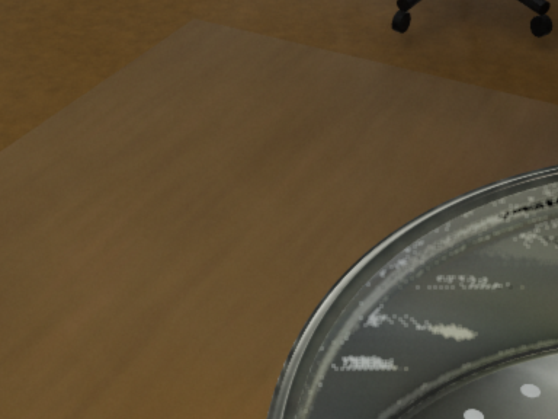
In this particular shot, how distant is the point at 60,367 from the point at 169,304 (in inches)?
9.52

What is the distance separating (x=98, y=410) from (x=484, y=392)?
1.342m

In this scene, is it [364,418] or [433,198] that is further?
[433,198]

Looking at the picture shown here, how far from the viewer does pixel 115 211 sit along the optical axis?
2.084 m

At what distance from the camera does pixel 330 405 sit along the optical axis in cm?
28.9

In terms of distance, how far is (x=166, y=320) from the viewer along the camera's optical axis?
1804mm

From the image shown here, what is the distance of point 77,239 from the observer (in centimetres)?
200.1

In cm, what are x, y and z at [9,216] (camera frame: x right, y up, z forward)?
(-55.2, -1.3, 206.2)

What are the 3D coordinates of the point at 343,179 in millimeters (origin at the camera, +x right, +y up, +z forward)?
(139, 64, 2205)

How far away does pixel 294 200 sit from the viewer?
2.135 metres

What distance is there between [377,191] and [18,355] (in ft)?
2.777

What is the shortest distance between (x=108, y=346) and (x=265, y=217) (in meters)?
0.484

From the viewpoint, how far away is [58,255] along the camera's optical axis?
195.6 centimetres

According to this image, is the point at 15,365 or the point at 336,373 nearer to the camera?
the point at 336,373

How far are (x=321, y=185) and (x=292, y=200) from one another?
3.36 inches

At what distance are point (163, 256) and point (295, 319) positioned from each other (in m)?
0.310

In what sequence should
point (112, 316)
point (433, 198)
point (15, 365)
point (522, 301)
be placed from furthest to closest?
point (433, 198) > point (112, 316) > point (15, 365) > point (522, 301)

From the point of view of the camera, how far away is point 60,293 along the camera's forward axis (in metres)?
1.860

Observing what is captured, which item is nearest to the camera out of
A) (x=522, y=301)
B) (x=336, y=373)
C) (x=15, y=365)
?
(x=336, y=373)

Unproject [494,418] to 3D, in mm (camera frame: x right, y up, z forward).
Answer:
(72, -69, 339)

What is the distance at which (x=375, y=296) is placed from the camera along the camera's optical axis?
0.929 ft

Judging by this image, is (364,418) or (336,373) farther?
(364,418)

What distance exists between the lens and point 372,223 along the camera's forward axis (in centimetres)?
207.1
